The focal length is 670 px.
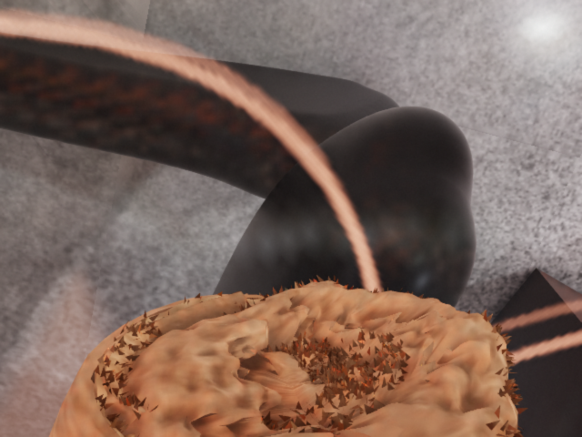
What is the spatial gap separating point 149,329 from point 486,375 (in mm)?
55

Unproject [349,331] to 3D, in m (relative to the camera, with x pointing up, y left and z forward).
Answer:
(-0.020, -0.011, 0.121)

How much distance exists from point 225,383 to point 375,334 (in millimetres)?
31

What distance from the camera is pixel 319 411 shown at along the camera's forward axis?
101 millimetres

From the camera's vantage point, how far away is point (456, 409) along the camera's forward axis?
0.094m

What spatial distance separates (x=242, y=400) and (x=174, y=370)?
0.037 ft

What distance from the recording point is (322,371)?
0.113 m

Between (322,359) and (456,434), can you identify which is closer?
(456,434)

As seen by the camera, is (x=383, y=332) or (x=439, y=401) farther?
(x=383, y=332)

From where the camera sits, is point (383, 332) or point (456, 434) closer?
point (456, 434)

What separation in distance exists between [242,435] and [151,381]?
16mm

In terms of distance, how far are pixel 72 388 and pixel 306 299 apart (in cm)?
4.8

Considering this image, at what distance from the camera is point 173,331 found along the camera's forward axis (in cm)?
11.3

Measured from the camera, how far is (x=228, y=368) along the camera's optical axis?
0.103m

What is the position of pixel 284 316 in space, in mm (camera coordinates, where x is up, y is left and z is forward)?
(-18, 1, 123)

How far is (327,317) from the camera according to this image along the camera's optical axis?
0.413 ft

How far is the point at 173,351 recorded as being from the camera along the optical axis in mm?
107

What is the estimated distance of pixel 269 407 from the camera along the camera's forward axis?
3.99 inches

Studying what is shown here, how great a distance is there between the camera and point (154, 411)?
9.4 cm

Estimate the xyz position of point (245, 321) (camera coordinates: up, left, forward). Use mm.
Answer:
(-18, 8, 114)
